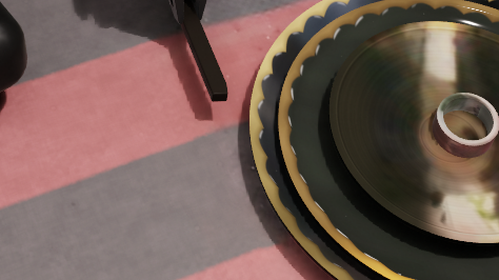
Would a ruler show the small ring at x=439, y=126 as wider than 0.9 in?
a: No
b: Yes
b
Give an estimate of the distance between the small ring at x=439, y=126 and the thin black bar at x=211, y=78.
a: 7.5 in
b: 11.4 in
a
